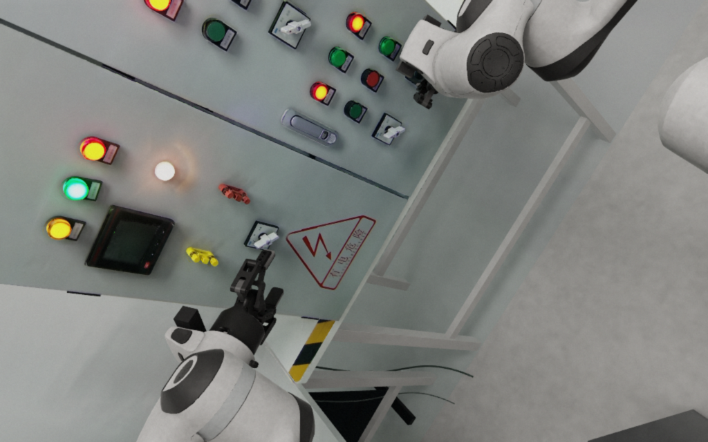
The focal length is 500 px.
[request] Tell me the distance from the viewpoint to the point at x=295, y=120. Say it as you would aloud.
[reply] Thirty-three inches
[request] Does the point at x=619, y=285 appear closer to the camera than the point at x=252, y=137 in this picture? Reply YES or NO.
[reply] NO
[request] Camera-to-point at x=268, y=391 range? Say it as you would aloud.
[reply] Twenty-three inches
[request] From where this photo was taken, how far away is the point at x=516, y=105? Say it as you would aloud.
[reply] Eighty-three inches
